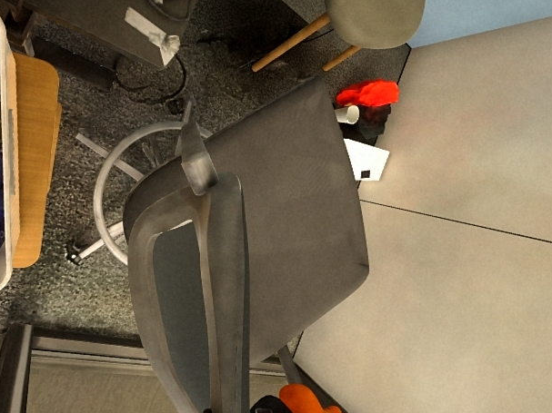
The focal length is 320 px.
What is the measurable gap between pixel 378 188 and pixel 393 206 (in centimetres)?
13.7

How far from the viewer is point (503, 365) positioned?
4.277ft

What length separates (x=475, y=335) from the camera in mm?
1378

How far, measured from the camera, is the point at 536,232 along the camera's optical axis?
1346mm

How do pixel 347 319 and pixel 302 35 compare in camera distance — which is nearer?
pixel 302 35

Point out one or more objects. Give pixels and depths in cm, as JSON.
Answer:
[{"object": "grey office chair", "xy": [259, 259], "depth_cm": 62.0}, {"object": "red-orange cloth", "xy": [372, 90], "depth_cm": 158.9}]

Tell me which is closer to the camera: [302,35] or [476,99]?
[302,35]

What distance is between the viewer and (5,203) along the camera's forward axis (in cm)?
27.2

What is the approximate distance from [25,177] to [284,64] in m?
1.28

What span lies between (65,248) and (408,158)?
164.3 centimetres

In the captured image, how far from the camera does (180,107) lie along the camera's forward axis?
1177 millimetres

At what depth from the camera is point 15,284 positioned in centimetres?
94.6

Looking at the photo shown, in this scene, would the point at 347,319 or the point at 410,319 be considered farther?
the point at 347,319

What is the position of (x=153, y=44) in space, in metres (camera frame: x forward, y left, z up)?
(0.410, 0.181, 0.237)

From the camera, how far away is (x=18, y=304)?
0.97 metres

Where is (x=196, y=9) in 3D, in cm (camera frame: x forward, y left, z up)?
(113.3, 32.0, 77.7)

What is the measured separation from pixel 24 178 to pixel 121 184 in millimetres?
737

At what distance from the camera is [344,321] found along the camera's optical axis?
174.3 cm
